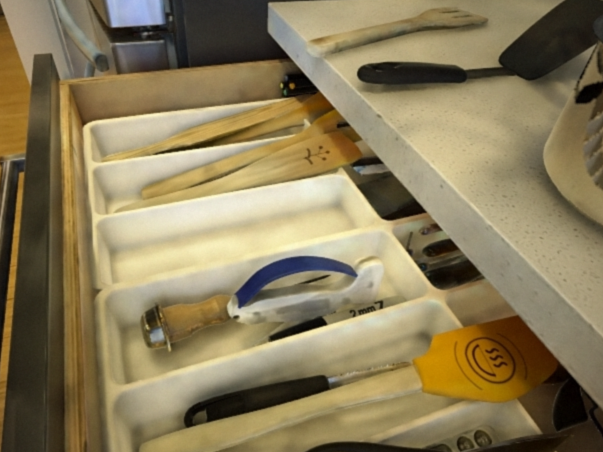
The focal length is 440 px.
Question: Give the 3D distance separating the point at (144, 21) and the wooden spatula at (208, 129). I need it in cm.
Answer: 16.8 centimetres

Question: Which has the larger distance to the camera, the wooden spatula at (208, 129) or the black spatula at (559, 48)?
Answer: the wooden spatula

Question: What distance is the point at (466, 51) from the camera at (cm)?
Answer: 52.3 centimetres

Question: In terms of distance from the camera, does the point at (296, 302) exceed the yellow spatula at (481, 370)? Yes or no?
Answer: yes

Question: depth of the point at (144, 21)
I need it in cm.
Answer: 58.9 centimetres

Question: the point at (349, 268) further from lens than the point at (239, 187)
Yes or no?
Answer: no

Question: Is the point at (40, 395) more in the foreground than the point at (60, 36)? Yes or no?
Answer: yes

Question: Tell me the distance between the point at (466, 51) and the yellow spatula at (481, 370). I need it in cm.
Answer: 37.5 centimetres

